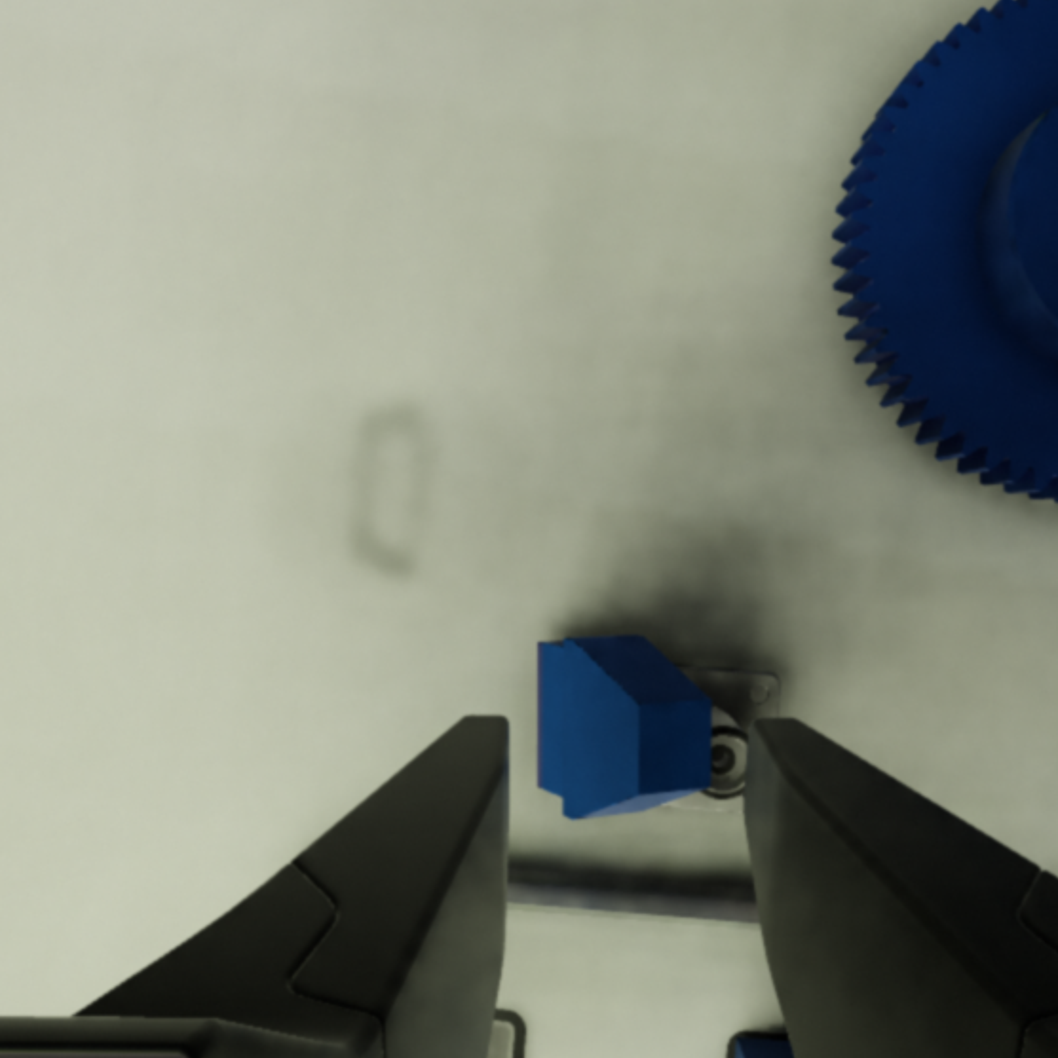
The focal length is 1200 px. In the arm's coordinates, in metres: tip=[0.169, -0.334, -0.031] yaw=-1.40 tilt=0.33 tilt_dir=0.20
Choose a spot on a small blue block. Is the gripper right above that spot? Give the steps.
Small blue block: pixel (603, 728)
Going straight down, the gripper lands at: (615, 735)
Offset right in the picture ≈ -0.001 m
Offset up in the picture ≈ 0.000 m
Picture right, in the arm's axes = (cos(yaw), sin(yaw)) = (cos(-1.40), sin(-1.40)) = (0.170, -0.985)
Picture up, in the arm's axes = (-sin(yaw), cos(yaw)) = (0.985, 0.170)
Move = offset right × picture right + offset up × picture up = -0.001 × (0.170, -0.985) + 0.000 × (0.985, 0.170) = (0.000, 0.001) m
New position = tip + move = (0.169, -0.334) + (0.000, 0.001) = (0.169, -0.333) m
Length of the move = √(0.000² + 0.001²) = 0.001 m
Lined up (within 0.02 m)? 0.001 < 0.02, so yes
